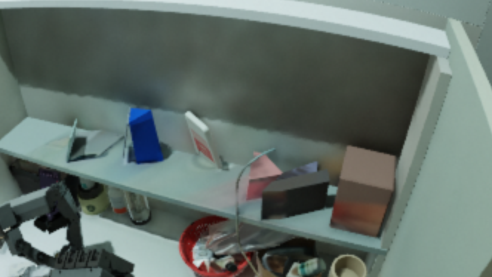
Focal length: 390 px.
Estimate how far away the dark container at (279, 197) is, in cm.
73.3
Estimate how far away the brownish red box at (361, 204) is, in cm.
73.4
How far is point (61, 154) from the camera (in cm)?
82.7
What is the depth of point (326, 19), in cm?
53.6
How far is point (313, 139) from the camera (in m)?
0.774
